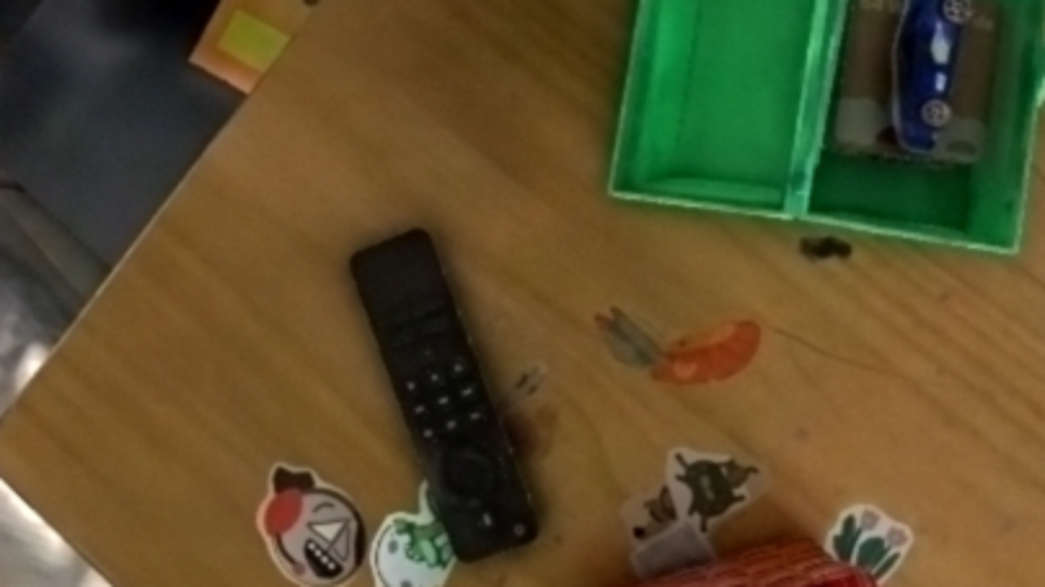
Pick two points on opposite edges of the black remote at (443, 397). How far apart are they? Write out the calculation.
True span ≈ 15.0 cm
Edges: (384, 240), (501, 552)
Apparent span = √((501 − 384)² + (552 − 240)²) = 333 px
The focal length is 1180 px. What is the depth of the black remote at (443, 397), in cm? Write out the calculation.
Depth = focal length × true span ÷ apparent span = 1180 × 15.0 ÷ 333 = 53.2 cm
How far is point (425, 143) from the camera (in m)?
0.56
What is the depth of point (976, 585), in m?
0.50
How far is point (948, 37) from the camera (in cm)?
45.8
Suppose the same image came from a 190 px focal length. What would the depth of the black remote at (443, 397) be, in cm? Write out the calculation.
Depth = focal length × true span ÷ apparent span = 190 × 15.0 ÷ 333 = 8.6 cm
